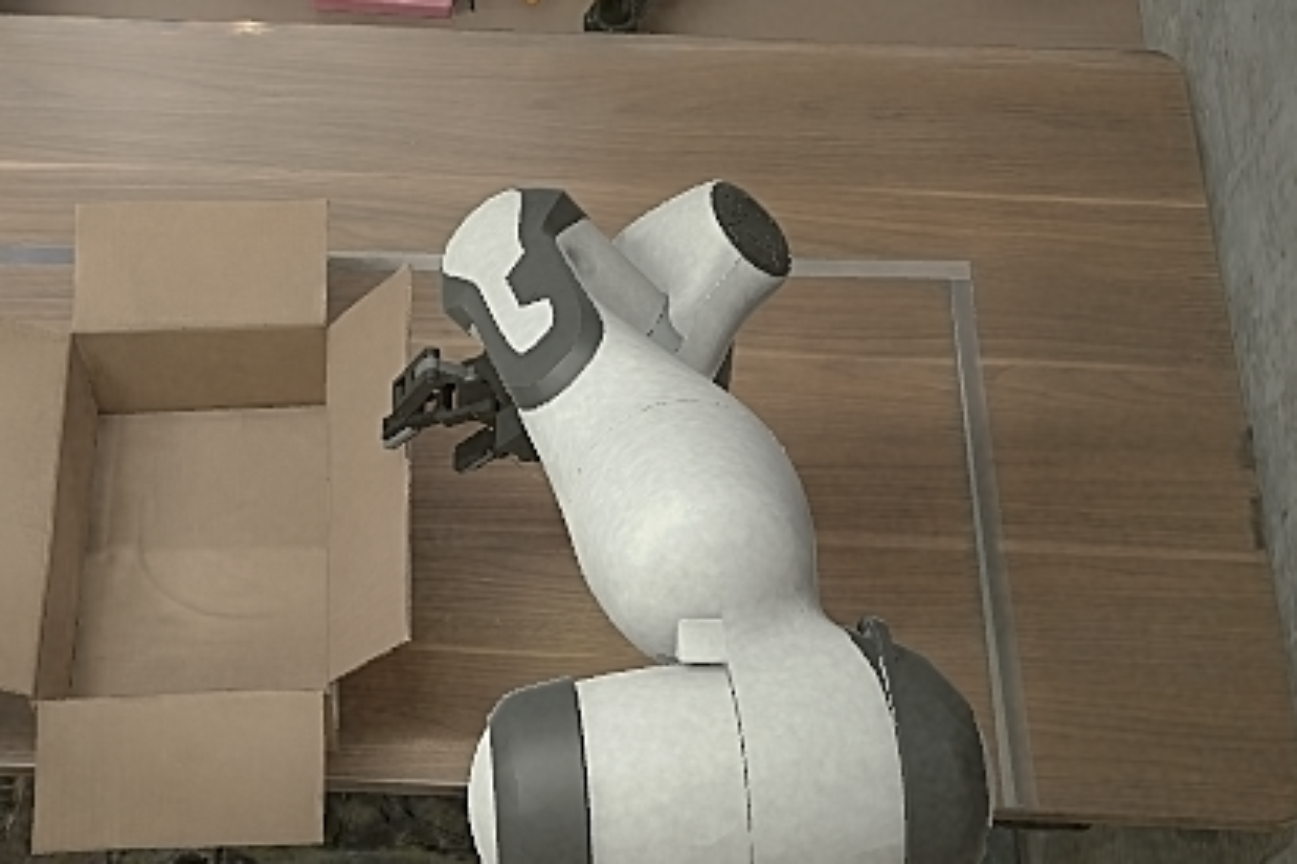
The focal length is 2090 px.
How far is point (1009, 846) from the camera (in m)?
2.401
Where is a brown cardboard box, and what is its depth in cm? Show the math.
Location: (240, 460)
Opposite edges: (147, 201), (147, 847)
Size in pixels = 847 - 201 = 646 px
Actual size ≈ 51.1 cm
Distance = focal length × actual size / size in pixels = 2090 × 51.1 / 646 = 165.3 cm
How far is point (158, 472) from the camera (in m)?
1.718
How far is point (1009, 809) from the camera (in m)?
1.569
